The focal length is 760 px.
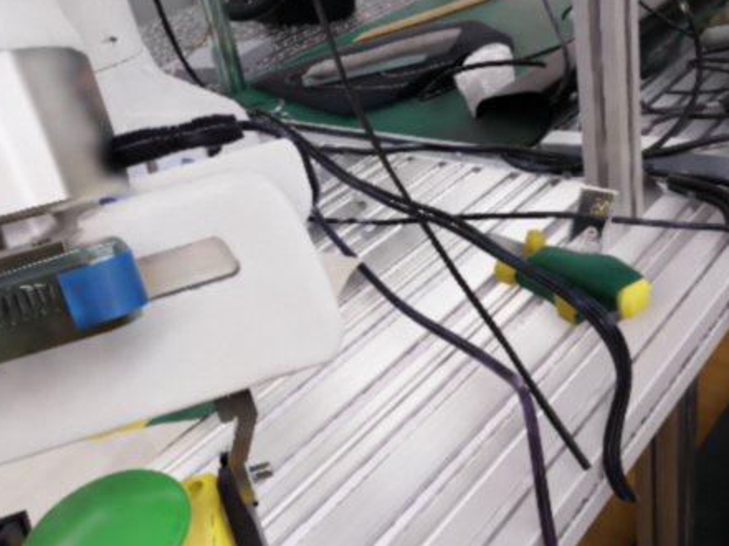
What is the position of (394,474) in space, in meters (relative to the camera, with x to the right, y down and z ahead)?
(0.015, 0.103, 0.382)

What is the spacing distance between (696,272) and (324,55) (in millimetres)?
897

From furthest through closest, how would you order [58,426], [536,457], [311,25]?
[311,25] > [536,457] > [58,426]

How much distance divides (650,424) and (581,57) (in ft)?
0.77

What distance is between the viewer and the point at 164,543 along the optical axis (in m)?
0.25

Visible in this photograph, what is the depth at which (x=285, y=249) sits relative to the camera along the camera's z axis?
25.8cm

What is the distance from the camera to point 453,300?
0.51 m

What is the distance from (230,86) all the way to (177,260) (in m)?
0.98

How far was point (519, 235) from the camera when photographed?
22.03 inches

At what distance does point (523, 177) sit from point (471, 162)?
6.9cm

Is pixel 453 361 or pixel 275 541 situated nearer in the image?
pixel 275 541

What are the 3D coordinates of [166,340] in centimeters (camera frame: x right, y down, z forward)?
(-6.7, 2.3, 25.8)

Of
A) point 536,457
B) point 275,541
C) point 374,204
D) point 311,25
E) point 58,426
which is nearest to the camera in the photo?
point 58,426

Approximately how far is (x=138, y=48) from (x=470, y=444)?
0.48 meters

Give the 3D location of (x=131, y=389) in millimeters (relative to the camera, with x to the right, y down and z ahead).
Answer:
(-79, 40, 259)

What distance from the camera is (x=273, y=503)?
0.38m

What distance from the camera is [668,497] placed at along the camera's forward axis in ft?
2.11

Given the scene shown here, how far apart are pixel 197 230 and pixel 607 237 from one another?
33.8cm

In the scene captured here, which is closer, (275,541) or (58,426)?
(58,426)

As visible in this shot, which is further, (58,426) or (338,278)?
(338,278)

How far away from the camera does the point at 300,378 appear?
0.47 metres

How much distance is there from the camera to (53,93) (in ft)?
0.78

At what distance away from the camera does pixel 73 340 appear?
0.21 m
